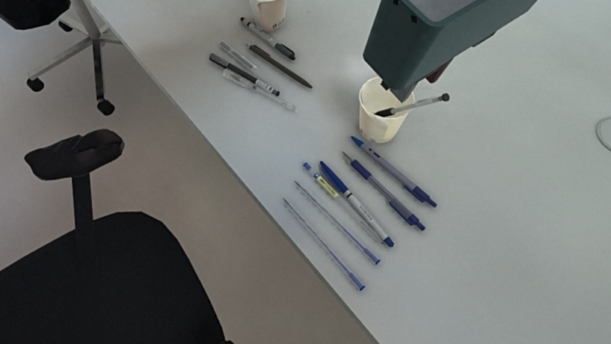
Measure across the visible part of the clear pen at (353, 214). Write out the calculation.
Real span ~ 14.1 cm
Edges: (304, 163), (383, 245)
Span in pixels = sqrt((383 - 304)**2 + (245 - 163)**2) = 114 px
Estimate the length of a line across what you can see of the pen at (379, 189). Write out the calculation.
Real span ~ 13.9 cm
Edges: (341, 152), (423, 230)
Span in pixels = sqrt((423 - 341)**2 + (230 - 152)**2) = 113 px
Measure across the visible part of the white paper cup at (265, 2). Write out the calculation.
Real span ~ 5.9 cm
Edges: (250, 2), (286, 2)
Span in pixels = 286 - 250 = 36 px
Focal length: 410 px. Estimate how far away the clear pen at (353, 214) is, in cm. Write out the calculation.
Distance = focal length * real span / span in pixels = 410 * 14.1 / 114 = 50.7 cm
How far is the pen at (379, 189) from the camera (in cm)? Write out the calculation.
Distance = focal length * real span / span in pixels = 410 * 13.9 / 113 = 50.4 cm
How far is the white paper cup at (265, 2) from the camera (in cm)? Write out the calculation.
Distance = focal length * real span / span in pixels = 410 * 5.9 / 36 = 67.2 cm
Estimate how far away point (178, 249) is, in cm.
80.1
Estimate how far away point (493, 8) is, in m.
0.266
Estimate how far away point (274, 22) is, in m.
0.691
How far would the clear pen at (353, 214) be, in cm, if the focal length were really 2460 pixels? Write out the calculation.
Distance = focal length * real span / span in pixels = 2460 * 14.1 / 114 = 304.3 cm
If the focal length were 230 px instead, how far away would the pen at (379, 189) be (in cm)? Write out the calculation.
Distance = focal length * real span / span in pixels = 230 * 13.9 / 113 = 28.3 cm
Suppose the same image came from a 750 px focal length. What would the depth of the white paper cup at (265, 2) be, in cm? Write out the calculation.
Distance = focal length * real span / span in pixels = 750 * 5.9 / 36 = 122.9 cm
